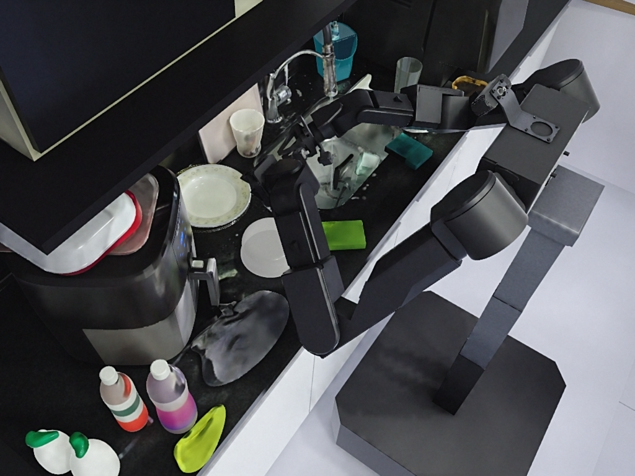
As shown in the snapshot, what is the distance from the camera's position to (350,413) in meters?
1.801

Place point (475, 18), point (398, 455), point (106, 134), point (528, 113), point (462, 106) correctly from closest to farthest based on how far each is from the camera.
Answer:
point (106, 134), point (528, 113), point (462, 106), point (475, 18), point (398, 455)

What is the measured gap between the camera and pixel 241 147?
158.0 cm

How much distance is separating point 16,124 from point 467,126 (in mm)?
1131

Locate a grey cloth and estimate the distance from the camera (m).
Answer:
(259,312), 1.280 m

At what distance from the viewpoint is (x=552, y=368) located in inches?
75.89

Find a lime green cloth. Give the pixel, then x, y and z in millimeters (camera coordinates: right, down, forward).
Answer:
[195,455], at (-237, 422, 1106)

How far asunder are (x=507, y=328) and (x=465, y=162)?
94.9 centimetres

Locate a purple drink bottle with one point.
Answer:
(183, 414)

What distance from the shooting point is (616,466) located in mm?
1983

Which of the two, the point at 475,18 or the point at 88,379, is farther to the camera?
the point at 475,18

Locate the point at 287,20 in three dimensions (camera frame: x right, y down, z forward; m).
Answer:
(-0.042, -0.306, 0.801)

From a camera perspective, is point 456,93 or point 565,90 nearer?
point 565,90

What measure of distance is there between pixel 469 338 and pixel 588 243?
4.564 feet

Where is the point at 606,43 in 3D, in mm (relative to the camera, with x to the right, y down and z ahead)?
(1210, -817, 2387)

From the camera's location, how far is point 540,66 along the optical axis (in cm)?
262.0

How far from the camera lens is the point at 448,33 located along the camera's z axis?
5.410 feet

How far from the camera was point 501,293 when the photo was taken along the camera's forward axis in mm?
1294

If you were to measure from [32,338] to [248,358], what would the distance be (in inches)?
18.94

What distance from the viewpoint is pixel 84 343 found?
1118mm
